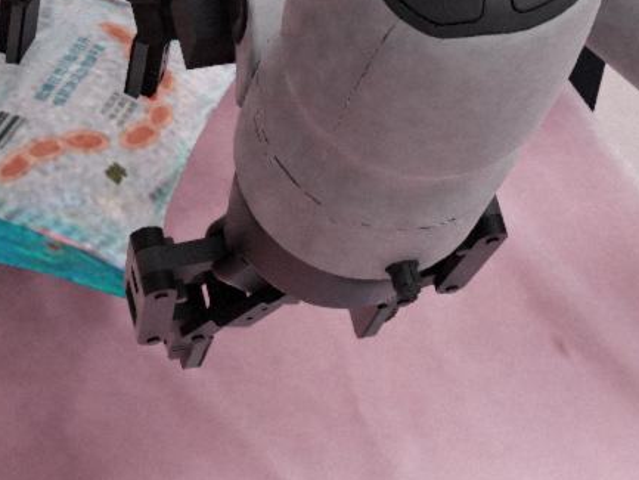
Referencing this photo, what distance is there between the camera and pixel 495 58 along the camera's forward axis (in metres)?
0.780

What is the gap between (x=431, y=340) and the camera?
4.191 feet

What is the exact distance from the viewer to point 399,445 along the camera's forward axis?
4.017 feet

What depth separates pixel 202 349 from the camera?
1.056 meters

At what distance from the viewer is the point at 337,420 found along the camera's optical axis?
1.231m

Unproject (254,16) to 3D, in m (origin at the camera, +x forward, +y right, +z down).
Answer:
(0.912, -0.021, -0.073)

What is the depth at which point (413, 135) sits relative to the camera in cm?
81.6

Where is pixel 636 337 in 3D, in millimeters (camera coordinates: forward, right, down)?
(1297, 147, 45)

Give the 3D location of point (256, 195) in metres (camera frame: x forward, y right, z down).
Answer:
(0.911, -0.021, -0.014)

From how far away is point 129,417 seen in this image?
121.6cm

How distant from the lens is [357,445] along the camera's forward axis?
1221 mm

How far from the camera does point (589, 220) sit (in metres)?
1.356

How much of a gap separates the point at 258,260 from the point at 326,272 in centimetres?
3.2

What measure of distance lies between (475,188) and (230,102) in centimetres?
52.5

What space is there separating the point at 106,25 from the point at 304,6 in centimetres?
46.8

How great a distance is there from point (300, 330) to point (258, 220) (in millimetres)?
355
